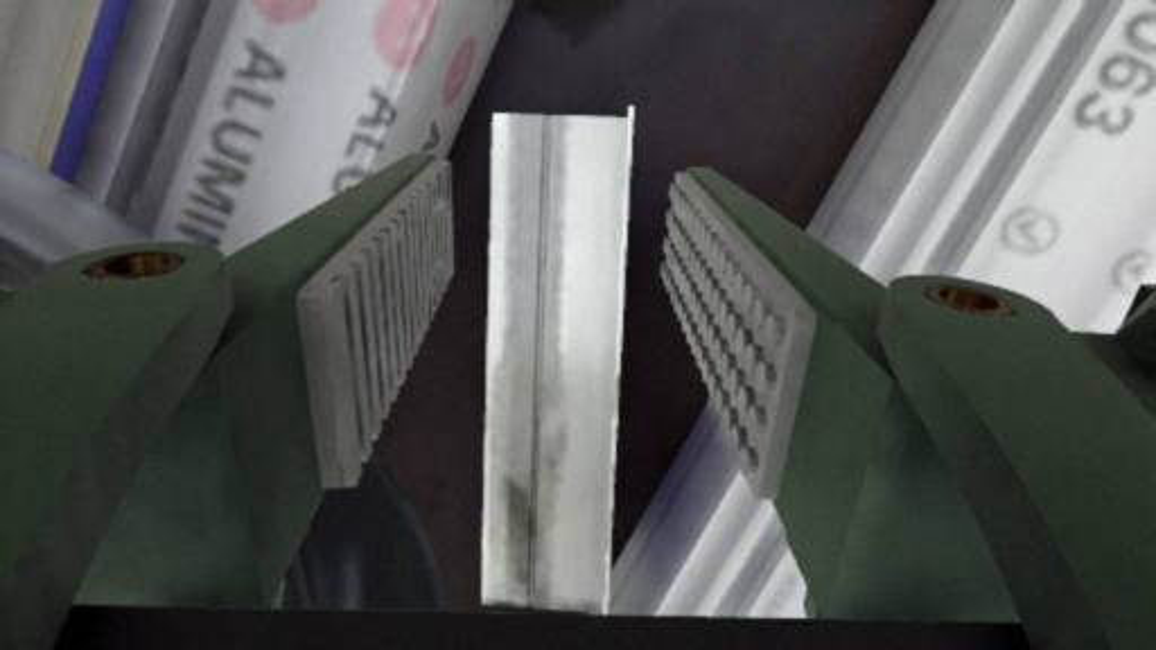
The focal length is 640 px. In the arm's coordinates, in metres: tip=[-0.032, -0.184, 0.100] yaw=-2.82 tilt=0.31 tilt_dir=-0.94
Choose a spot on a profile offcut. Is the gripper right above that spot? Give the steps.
Profile offcut: pixel (576, 357)
Where the gripper would land: (566, 226)
Gap right in the image ≈ 0.003 m
Gap up in the image ≈ -0.028 m
Image right, in the arm's axes = (cos(yaw), sin(yaw)) = (cos(-2.82), sin(-2.82)) = (-0.949, -0.316)
Image up, in the arm's axes = (-sin(yaw), cos(yaw)) = (0.316, -0.949)
Move = gap right × image right + gap up × image up = 0.003 × (-0.949, -0.316) + (-0.028) × (0.316, -0.949) = (-0.012, 0.026) m
Goal = tip + move = (-0.032, -0.184) + (-0.012, 0.026) = (-0.044, -0.158) m
Length of the move = √((-0.012)² + 0.026²) = 0.029 m
Lined up (within 0.02 m)? 0.029 ≥ 0.02, so no
